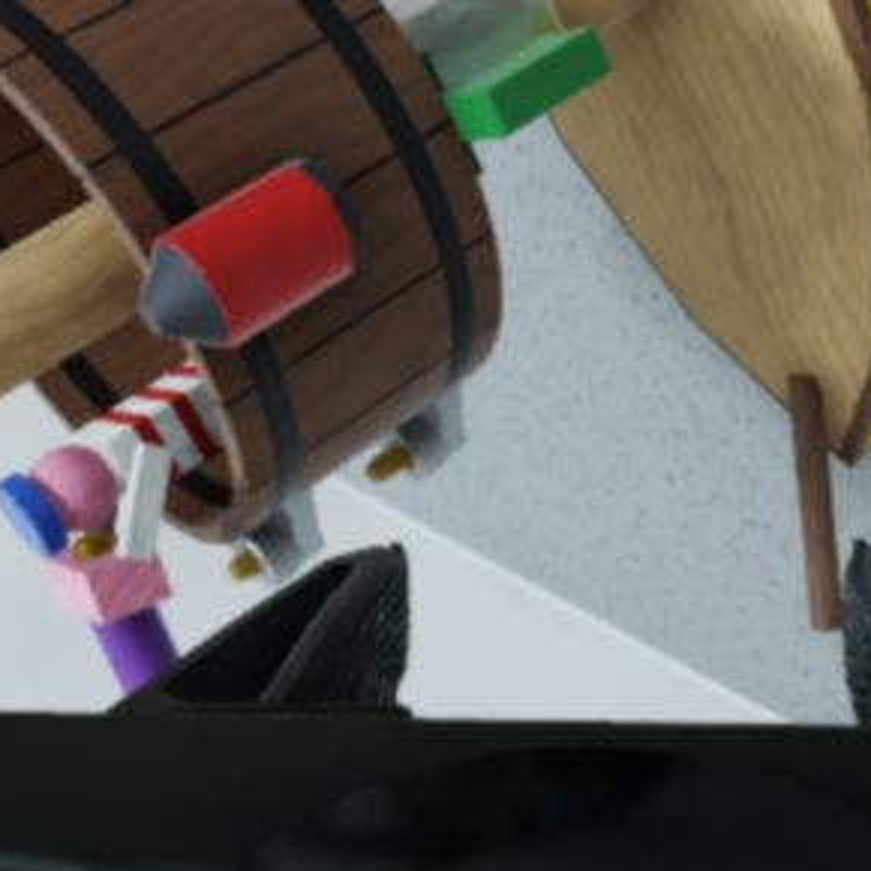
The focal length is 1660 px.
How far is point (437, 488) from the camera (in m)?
0.66
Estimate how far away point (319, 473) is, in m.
0.28
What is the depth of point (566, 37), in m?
0.27
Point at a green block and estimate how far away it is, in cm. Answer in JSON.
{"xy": [533, 73], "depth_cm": 26.1}
